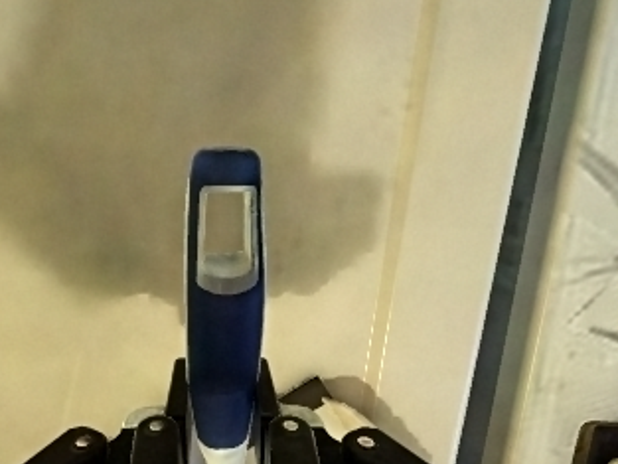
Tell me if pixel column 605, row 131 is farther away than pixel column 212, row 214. Yes
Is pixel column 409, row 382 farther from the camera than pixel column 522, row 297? No
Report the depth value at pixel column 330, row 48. 6.9 in
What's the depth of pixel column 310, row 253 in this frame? 7.4 in
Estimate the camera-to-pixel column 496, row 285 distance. 14.3 in
